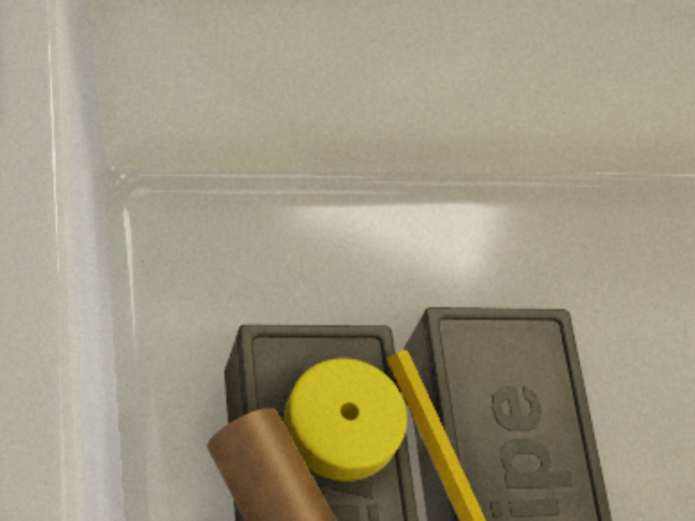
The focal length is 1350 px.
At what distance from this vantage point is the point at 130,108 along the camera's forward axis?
42.6 cm

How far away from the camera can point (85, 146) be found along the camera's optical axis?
41.2cm

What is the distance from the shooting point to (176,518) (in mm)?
393

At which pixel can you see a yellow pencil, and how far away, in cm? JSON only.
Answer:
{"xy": [464, 496], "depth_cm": 37.7}

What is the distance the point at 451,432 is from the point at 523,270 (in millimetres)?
89

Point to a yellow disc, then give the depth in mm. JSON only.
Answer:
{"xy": [336, 423], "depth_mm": 374}

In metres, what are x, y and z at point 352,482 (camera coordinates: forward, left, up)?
(0.378, -0.002, -0.062)

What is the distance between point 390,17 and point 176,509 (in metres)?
0.161

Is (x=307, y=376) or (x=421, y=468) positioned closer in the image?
(x=307, y=376)

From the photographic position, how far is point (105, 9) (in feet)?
1.276

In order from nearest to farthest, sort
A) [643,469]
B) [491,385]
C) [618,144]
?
[491,385] → [643,469] → [618,144]

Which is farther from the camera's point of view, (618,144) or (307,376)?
(618,144)

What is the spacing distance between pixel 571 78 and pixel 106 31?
15.4cm

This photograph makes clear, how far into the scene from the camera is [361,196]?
463 mm

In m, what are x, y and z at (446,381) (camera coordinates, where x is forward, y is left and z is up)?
(0.402, -0.030, -0.036)

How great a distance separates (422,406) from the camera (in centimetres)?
38.8

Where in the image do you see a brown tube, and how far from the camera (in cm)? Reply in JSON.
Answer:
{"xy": [273, 482], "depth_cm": 35.0}

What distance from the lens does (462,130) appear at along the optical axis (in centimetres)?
46.0

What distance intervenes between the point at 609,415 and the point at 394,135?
0.388 feet

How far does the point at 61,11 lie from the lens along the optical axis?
35.6 centimetres
